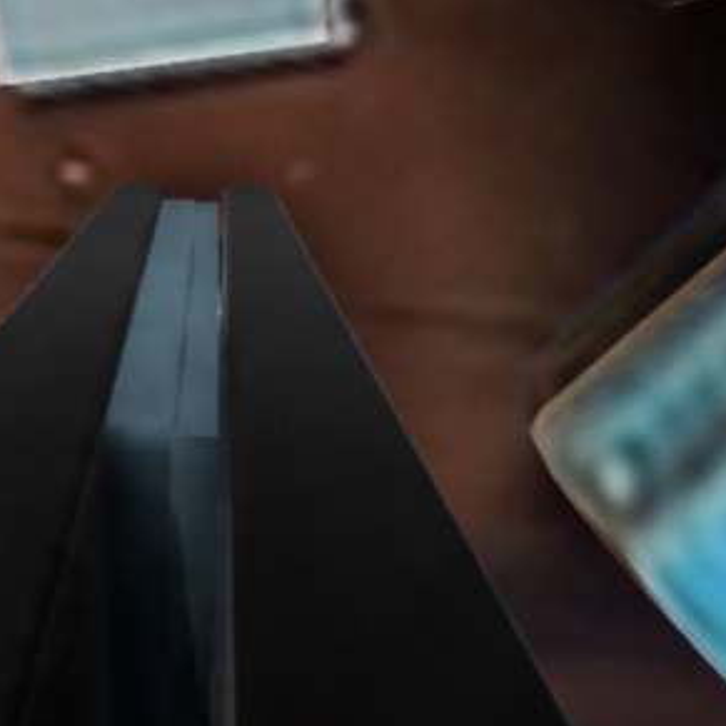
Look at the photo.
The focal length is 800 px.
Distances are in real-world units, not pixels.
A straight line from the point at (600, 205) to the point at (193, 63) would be 4 cm long.
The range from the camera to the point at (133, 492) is 3 cm.
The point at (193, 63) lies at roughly 6 cm from the camera.
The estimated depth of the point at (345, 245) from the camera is 7 cm.
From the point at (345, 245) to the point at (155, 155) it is 2 cm.
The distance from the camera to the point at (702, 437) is 6 cm.
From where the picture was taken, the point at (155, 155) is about 7 cm away.
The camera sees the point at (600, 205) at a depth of 8 cm.
